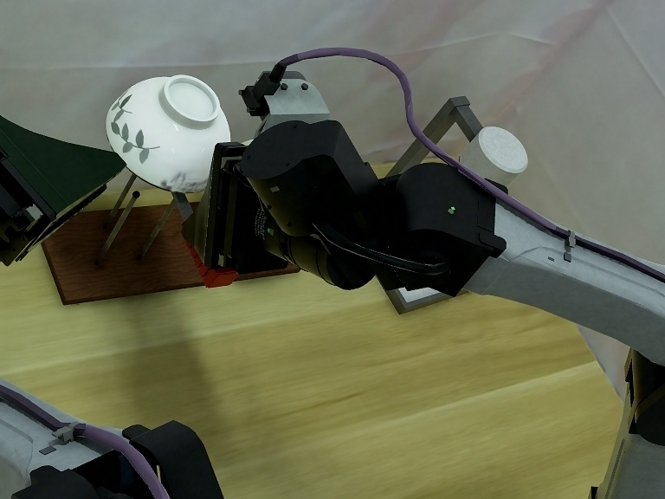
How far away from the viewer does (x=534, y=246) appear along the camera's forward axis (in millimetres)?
774

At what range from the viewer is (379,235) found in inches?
30.62

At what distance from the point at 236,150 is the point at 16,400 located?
1.100 ft

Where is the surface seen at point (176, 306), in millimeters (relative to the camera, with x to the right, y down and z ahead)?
(-159, 58, 1129)

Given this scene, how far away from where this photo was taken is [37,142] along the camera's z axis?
28.53 inches

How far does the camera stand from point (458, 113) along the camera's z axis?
123.0 cm

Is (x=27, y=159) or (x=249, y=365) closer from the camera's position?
(x=27, y=159)

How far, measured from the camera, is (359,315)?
1241mm

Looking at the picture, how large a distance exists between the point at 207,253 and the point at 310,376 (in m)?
0.314

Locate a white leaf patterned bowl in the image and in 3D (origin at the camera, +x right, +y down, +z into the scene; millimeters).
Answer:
[169, 153], at (-138, -81, 937)

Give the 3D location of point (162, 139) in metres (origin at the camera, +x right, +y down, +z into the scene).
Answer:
(-0.143, -0.093, 0.934)

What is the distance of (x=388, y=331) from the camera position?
1248mm

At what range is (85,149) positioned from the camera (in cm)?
75.3

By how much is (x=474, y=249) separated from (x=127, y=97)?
1.193 ft

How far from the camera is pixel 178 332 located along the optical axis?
111.2cm

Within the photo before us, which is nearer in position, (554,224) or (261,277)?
(554,224)

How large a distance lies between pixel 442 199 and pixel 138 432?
30.7 cm

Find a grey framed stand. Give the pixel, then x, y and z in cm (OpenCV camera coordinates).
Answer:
(506, 164), at (18.6, -9.1, 118.7)
